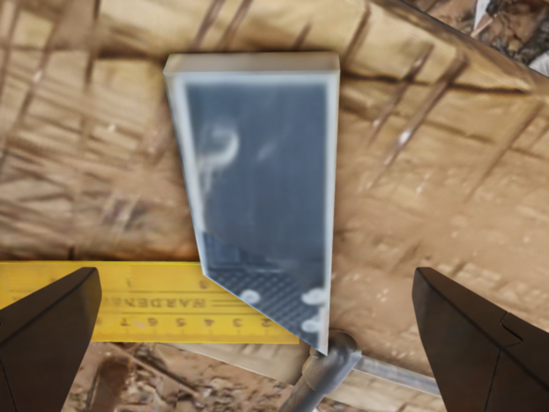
Please report the distance between the lens and the spot at (541, 339). A rough figure will do. Tell me briefly.

Around 0.13 meters.

Distance of the spot at (201, 208) from the lens? A rough figure will do. Tell me briefly.

0.19 meters.

What depth does the camera see the spot at (476, 354) at? A rough figure will do. Tell me briefly.

Roughly 0.13 meters.

How long would a straight line from the spot at (541, 339) to the spot at (13, 317) be? A rough figure will do. Tell me briefly.

Somewhere around 0.11 meters.

Measure how far the spot at (332, 347) and the spot at (514, 374) are from each other. A rough figure will do. Tell me briefly.

~0.13 meters

From where this photo was taken, how far away is the spot at (514, 374)? A rough figure will do. Tell me briefly.

Around 0.12 meters.

